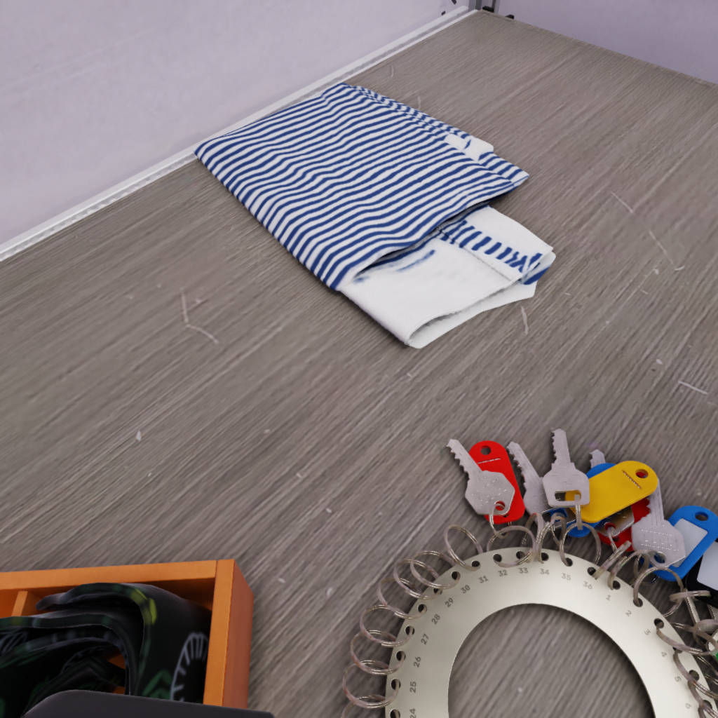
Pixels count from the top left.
Question: How much distance separates the camera from the spot at pixel (446,648)? Use mm. Leave out the unit.
Answer: 262

Question: Is it the case that the spot at pixel (89,703) lies farther from the camera than the spot at pixel (662,528)? Return a boolean.
Answer: False

Question: For the yellow plastic key tag @ (607,488) and the spot at pixel (649,389), whose distance to the camera is larger?
Answer: spot at pixel (649,389)

Question: The spot at pixel (676,92) is it farther from camera than the ring @ (702,634)? Return a boolean.
Answer: True

Question: Roughly how far is the yellow plastic key tag @ (607,488) from the ring @ (702,634) in the actual scene? Use mm. Leave out the unit.
Answer: 75

